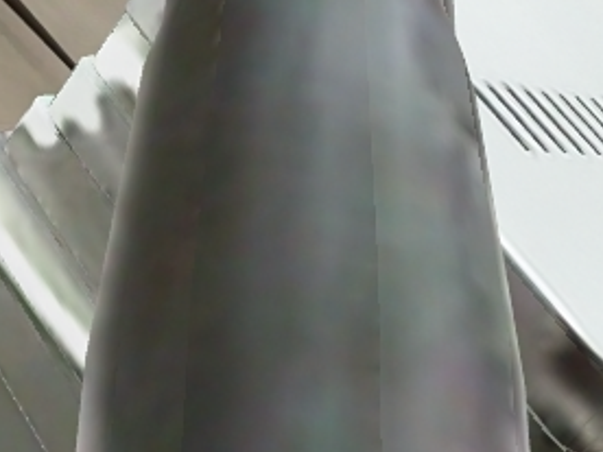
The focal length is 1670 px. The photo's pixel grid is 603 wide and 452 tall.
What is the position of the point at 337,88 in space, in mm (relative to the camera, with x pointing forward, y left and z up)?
(130, -3, 11)

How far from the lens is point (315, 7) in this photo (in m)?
0.136

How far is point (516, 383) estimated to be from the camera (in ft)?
0.414

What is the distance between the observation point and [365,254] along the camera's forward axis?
0.394ft

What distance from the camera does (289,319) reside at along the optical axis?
116mm

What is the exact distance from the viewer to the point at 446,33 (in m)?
0.143

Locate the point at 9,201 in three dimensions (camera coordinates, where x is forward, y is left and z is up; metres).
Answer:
(0.293, 0.051, 0.004)

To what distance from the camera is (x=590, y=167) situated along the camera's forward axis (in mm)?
283

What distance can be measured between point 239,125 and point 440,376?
0.026 m

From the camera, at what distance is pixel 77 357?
28.0 cm

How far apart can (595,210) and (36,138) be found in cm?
9.7

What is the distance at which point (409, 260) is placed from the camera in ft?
0.398

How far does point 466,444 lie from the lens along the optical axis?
115 millimetres

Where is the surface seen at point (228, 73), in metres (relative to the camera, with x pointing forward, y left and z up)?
(0.133, 0.006, 0.012)
